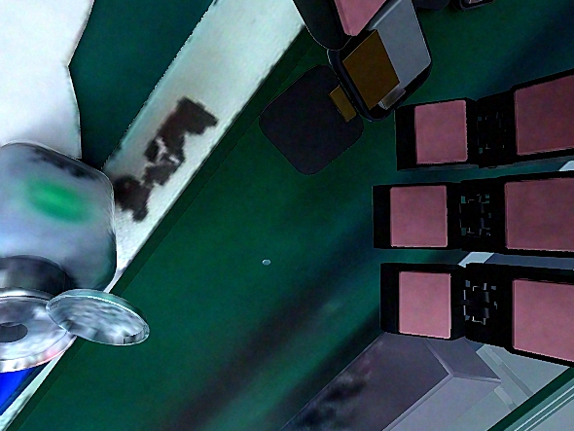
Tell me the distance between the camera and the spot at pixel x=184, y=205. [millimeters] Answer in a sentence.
Measured from the camera, the spot at pixel x=184, y=205 is 220 mm away.
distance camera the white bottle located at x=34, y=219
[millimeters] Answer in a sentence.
In this image, the depth of the white bottle located at x=34, y=219 is roughly 126 mm.
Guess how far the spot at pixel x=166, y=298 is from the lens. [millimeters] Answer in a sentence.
In camera coordinates, the spot at pixel x=166, y=298 has a depth of 261 mm.
